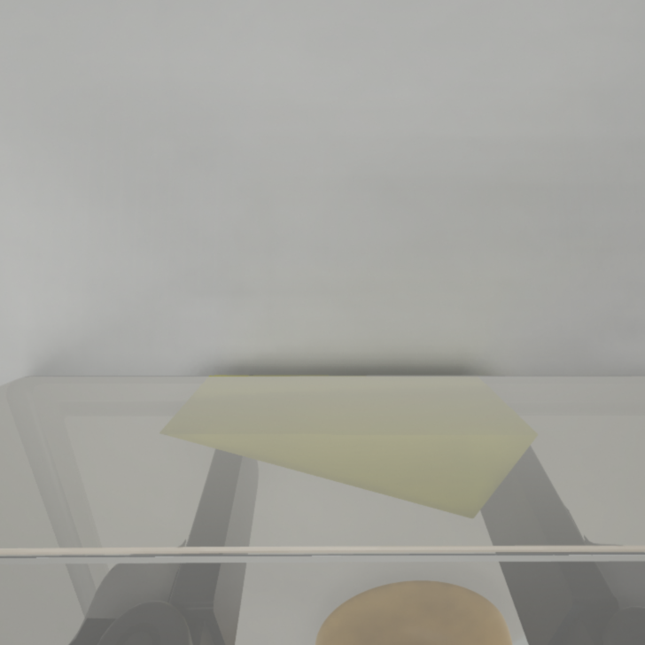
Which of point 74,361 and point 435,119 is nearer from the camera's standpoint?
point 435,119

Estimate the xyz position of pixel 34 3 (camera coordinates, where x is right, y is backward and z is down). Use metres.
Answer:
(-0.057, -0.079, -0.064)

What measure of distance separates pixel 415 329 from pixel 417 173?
0.127ft

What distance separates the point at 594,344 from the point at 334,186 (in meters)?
0.081

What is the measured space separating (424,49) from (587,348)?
0.278ft

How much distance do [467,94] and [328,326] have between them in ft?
0.201

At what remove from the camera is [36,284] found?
9.9cm

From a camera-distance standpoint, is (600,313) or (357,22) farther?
(600,313)

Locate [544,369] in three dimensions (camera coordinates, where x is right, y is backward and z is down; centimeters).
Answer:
(6.2, -10.5, 1.3)

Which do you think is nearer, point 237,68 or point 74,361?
point 237,68

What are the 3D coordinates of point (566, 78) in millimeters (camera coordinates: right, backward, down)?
(52, -81, -52)

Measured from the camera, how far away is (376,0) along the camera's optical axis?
0.253ft

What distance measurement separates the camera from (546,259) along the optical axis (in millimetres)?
95

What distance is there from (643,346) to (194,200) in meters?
0.123

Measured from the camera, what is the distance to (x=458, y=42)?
79 millimetres

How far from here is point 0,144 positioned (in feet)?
0.288

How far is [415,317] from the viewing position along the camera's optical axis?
101 millimetres

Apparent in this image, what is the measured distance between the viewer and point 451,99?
0.272 ft

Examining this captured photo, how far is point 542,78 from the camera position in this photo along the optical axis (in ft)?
0.266

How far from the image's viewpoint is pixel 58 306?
3.98 inches

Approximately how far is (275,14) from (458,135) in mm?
45
